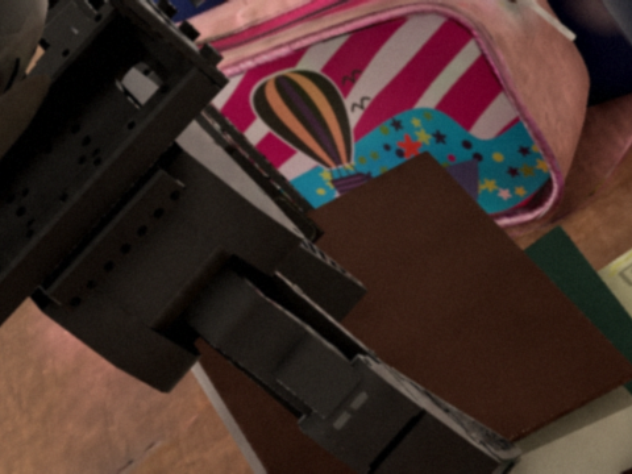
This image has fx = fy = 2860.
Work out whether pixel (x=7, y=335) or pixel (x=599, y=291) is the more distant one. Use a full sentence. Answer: Depth comparison of pixel (x=7, y=335) and pixel (x=599, y=291): the farther is pixel (x=7, y=335).
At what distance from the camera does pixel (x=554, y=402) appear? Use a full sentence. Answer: The camera is separated from pixel (x=554, y=402) by 0.835 m.
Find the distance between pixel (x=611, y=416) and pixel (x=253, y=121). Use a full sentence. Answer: The Euclidean distance from pixel (x=611, y=416) to pixel (x=253, y=121) measures 0.316 m.
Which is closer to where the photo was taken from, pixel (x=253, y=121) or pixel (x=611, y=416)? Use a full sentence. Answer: Comparing pixel (x=253, y=121) and pixel (x=611, y=416), the smaller distance from the camera belongs to pixel (x=611, y=416).
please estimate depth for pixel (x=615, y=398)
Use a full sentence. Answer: From the viewpoint of this photo, pixel (x=615, y=398) is 0.845 m away.
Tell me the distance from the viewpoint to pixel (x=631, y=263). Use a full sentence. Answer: The distance between the lens and pixel (x=631, y=263) is 0.993 m.
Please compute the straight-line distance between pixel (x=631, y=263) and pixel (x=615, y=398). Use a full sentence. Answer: A string stretched from pixel (x=631, y=263) to pixel (x=615, y=398) would measure 0.154 m.
